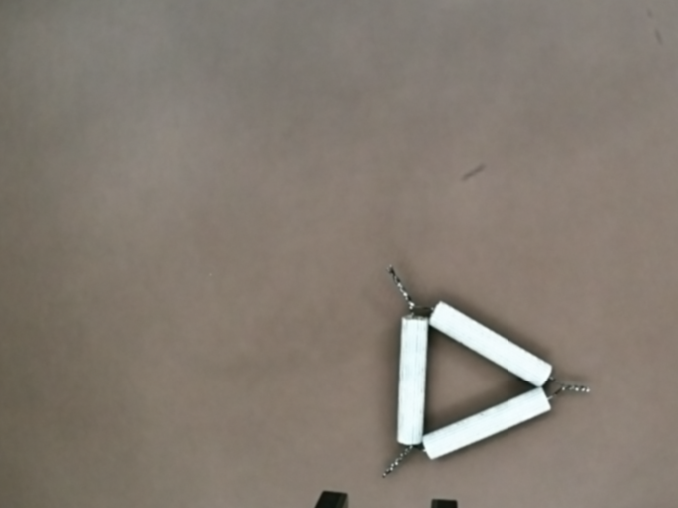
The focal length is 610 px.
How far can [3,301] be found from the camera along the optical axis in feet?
0.962

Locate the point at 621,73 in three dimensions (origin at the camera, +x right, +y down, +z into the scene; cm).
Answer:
(12.0, -8.0, 23.7)

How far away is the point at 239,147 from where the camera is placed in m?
0.268

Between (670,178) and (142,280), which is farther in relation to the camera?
(142,280)

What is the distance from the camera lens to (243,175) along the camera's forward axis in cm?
26.8

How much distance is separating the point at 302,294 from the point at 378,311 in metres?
0.034

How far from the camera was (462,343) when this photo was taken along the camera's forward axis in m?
0.251

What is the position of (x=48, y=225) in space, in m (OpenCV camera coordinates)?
(-0.148, -0.015, 0.287)

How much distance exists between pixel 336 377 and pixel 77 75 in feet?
0.643

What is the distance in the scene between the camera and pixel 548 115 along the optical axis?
0.799ft

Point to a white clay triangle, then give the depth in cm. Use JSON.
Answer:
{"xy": [406, 410], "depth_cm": 24.4}

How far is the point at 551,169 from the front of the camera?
24.4 cm

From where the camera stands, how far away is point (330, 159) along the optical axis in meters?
0.261

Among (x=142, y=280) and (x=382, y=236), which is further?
(x=142, y=280)

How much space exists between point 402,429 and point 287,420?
2.08 inches

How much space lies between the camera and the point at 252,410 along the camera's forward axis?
0.880 ft

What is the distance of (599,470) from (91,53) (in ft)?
1.027

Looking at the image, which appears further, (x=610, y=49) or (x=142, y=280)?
(x=142, y=280)
